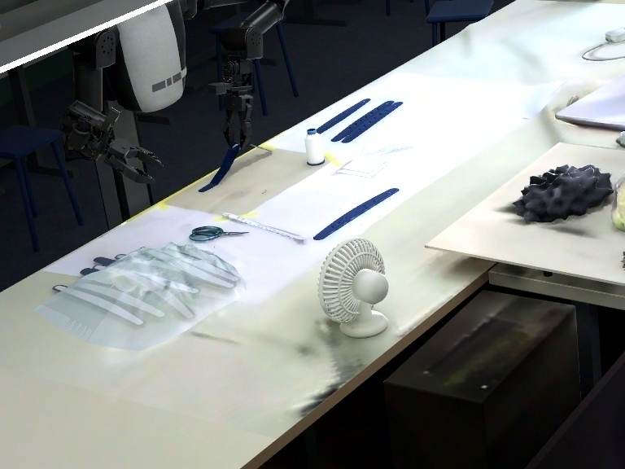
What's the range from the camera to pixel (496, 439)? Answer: 330 cm
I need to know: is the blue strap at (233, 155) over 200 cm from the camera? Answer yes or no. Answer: yes
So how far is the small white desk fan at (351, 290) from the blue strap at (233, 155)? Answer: 124 cm
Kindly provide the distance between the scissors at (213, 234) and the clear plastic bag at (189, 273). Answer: 34 cm
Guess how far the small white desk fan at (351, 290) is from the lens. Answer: 346 cm
